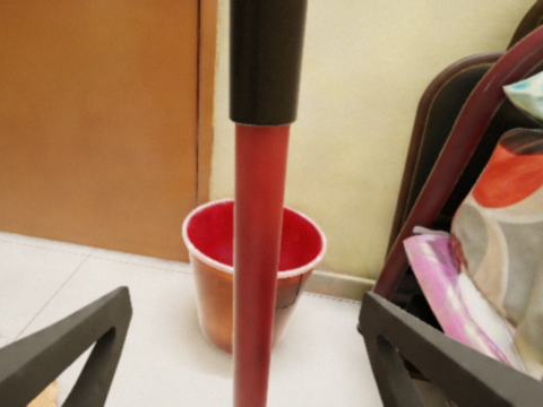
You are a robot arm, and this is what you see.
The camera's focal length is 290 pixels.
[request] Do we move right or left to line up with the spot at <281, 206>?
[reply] right
